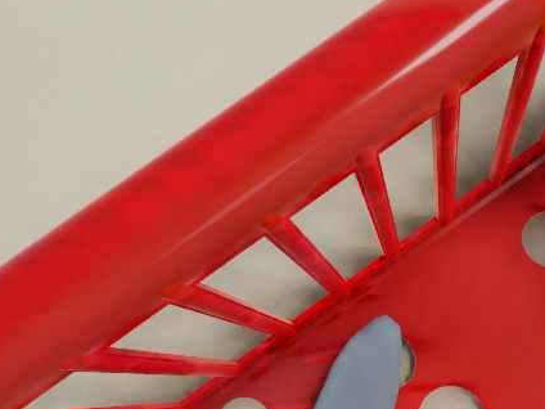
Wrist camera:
<question>How far does the red dish rack @ [472, 332] lie from the point of view of this shot?
(A) 2 inches (B) 8 inches (C) 4 inches (D) 1 inch</question>
<answer>(C) 4 inches</answer>
<question>How far does the camera sit from the point at [298, 252]?
(A) 3 inches (B) 1 inch (C) 7 inches</question>
<answer>(A) 3 inches</answer>
<question>Kindly provide the distance between the point at [49, 241] and the red dish rack @ [472, 332].
(A) 2 inches (B) 4 inches (C) 6 inches (D) 11 inches</question>
<answer>(B) 4 inches</answer>
<question>Verify: the point at [338, 404] has smaller depth from the camera than the point at [49, 241].
(A) Yes (B) No</question>
<answer>(B) No</answer>
<question>Distance of the point at [368, 381] from the lens?
(A) 4 inches (B) 6 inches</question>
<answer>(A) 4 inches</answer>
<question>What's the distance to the point at [162, 140] from the camera position?
(A) 9 inches (B) 6 inches</question>
<answer>(B) 6 inches</answer>
